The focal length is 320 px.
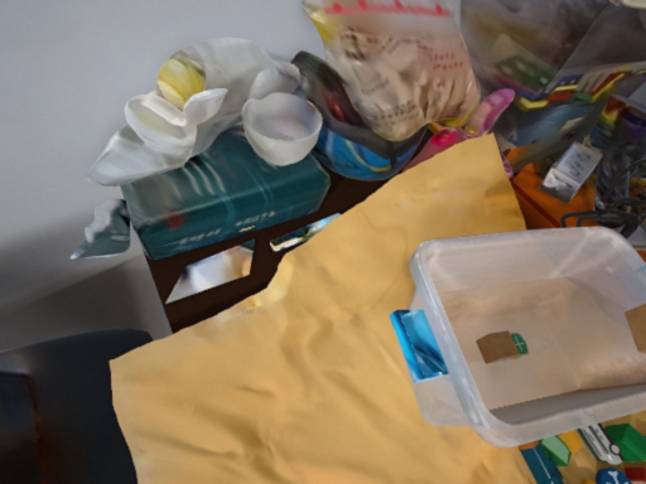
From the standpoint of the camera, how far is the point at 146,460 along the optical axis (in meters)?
0.287

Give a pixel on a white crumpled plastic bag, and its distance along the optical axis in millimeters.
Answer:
[194,82], 314 millimeters

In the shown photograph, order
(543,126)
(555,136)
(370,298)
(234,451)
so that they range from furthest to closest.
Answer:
(555,136) → (543,126) → (370,298) → (234,451)

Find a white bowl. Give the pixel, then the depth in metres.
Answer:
(275, 138), 0.437 metres

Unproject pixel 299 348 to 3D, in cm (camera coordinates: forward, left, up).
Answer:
(37.7, 2.8, -12.6)

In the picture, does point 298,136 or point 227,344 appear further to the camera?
point 298,136

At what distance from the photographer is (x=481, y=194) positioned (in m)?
0.499

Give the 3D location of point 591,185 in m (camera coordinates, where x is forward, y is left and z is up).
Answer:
(0.522, -0.439, 0.092)

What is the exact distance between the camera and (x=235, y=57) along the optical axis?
0.370m

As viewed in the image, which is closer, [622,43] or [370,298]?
[370,298]

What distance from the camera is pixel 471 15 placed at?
0.532 meters

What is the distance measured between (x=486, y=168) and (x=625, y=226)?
202 millimetres

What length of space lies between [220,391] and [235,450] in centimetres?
5.4

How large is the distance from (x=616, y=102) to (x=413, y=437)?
57.5cm

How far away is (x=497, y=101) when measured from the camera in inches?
18.00

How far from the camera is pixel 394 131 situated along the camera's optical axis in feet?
1.483

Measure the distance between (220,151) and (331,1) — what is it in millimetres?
258

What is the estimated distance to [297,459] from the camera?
1.051 feet

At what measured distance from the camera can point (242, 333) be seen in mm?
352
